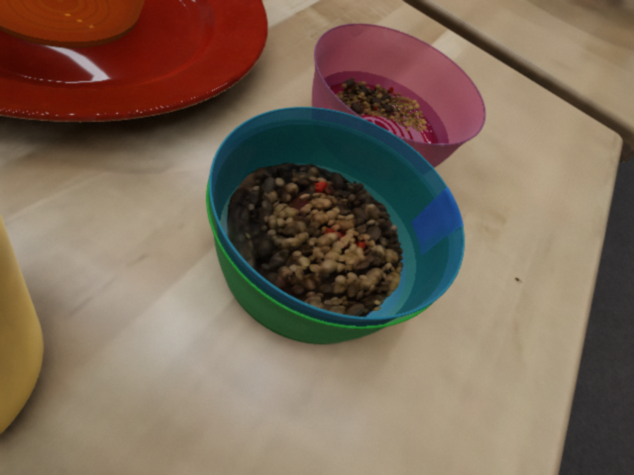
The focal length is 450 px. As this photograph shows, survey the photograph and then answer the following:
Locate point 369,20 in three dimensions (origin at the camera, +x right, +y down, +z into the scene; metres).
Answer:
(0.050, -0.204, 0.426)

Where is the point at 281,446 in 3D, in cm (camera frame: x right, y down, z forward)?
(-1.5, 8.7, 18.9)

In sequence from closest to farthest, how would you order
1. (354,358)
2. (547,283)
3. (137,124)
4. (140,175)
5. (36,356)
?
(36,356) < (354,358) < (140,175) < (137,124) < (547,283)

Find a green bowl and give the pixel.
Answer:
(307, 332)

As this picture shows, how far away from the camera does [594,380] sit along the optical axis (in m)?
1.49

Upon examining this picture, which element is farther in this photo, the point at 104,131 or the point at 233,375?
the point at 104,131

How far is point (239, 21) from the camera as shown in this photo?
12.71 inches

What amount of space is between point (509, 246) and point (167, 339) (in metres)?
0.22

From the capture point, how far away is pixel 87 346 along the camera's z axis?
189mm

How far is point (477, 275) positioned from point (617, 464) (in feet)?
4.84

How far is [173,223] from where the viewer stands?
236mm

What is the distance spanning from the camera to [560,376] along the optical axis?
252mm

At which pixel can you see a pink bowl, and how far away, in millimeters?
(434, 71), 334 millimeters

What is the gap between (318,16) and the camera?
0.40m

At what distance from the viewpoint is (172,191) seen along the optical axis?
24.7 cm

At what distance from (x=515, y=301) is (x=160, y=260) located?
0.673 ft

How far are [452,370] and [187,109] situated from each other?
0.719 feet

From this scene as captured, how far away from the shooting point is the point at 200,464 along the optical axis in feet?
0.58

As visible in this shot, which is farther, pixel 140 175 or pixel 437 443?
pixel 140 175
